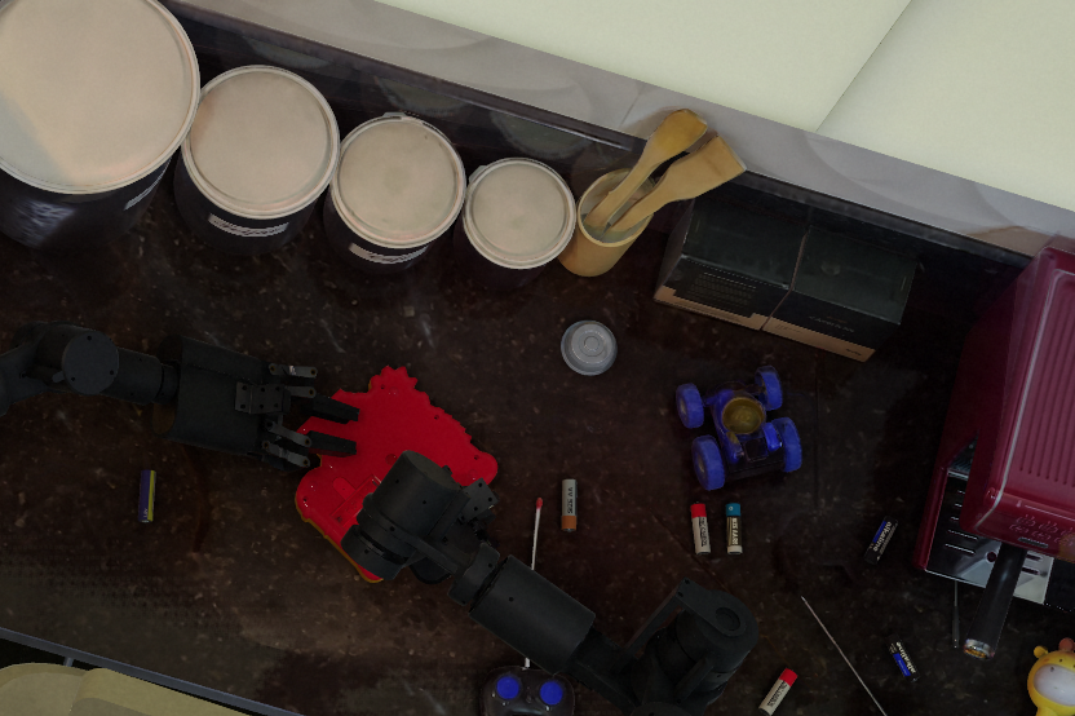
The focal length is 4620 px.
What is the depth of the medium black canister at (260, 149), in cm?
459.0
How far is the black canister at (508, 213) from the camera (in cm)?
449.8
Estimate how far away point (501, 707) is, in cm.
438.0
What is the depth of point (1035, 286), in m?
4.264
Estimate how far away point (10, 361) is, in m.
4.142
